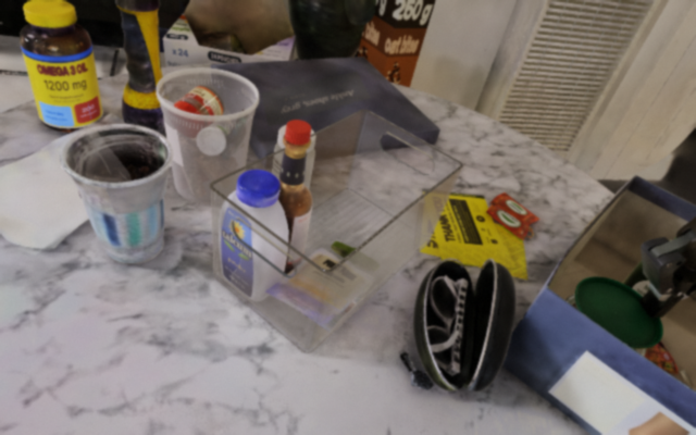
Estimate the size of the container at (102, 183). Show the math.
Real size ~ 14.2 cm
Opposite edges: (99, 126), (163, 245)
Size in the image = sqrt((163 - 99)**2 + (245 - 126)**2) = 135 px
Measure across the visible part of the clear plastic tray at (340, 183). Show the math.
Real size ~ 28.3 cm
Opposite edges: (233, 293), (406, 131)
Size in the image = sqrt((406 - 233)**2 + (293 - 131)**2) = 237 px
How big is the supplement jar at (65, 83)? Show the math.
Real size ~ 13.4 cm
Opposite edges: (51, 27), (77, 129)
Size in the image = sqrt((77 - 51)**2 + (129 - 27)**2) = 105 px
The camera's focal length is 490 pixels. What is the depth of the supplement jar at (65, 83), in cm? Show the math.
Distance = focal length * real size / size in the image = 490 * 13.4 / 105 = 62.5 cm
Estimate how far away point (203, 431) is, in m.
0.415
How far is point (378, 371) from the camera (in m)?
0.489
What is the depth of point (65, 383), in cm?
42.3
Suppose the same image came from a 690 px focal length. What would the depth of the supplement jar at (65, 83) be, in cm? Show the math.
Distance = focal length * real size / size in the image = 690 * 13.4 / 105 = 88.1 cm
